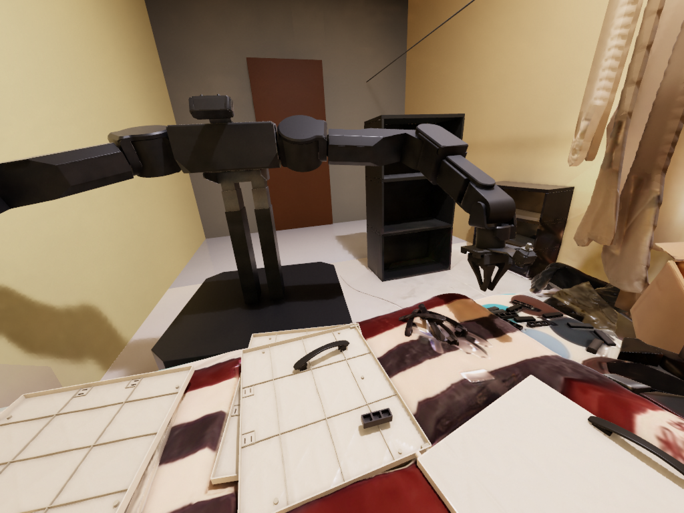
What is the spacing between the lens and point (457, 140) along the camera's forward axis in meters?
0.657

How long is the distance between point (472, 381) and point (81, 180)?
0.888 m

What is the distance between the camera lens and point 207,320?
878 millimetres

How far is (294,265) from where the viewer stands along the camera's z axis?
1.295 meters

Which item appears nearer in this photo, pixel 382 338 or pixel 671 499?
pixel 671 499

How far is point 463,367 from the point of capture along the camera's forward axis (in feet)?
1.500

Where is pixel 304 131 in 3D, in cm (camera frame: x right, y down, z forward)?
(-10.0, -33.1, 68.3)

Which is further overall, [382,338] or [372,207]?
[372,207]

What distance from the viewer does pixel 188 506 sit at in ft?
0.979

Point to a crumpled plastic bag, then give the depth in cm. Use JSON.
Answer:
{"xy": [602, 314], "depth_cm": 95.4}

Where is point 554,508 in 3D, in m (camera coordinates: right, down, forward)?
(0.221, 0.263, 0.268)

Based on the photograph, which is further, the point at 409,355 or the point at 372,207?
the point at 372,207

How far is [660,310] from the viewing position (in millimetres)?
599

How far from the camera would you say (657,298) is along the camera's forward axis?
61.8 cm

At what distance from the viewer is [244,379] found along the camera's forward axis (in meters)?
0.457

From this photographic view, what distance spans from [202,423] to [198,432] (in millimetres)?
13

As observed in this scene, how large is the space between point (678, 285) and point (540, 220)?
3.127 ft

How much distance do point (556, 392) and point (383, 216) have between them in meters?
1.172
